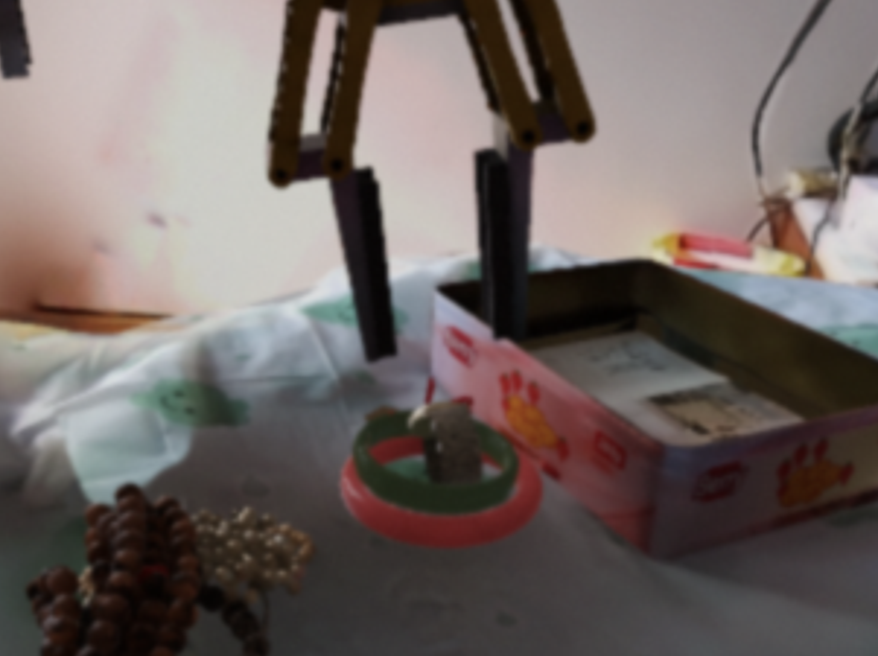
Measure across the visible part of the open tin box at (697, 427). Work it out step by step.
Real size: about 22.3 cm
Endpoints: (435, 313), (871, 504)
Apparent size = sqrt((871 - 435)^2 + (504 - 313)^2) = 476 px
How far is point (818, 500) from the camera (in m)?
0.397
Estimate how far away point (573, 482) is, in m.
0.413
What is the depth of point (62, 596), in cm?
28.5
